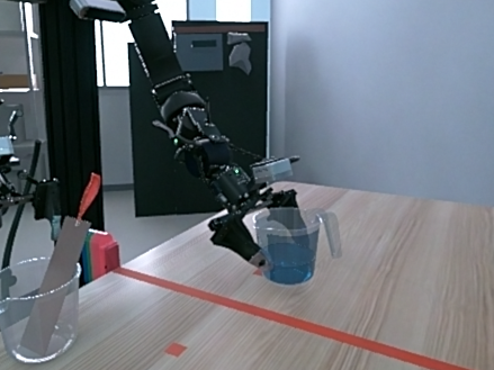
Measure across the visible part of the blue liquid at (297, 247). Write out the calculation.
Real size ≈ 11.1 cm
Opposite edges: (292, 208), (302, 284)
Size in pixels = √((302 − 292)² + (284 − 208)²) = 77 px
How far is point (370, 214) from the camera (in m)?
0.938
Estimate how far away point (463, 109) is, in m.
1.521
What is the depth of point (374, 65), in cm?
209.7
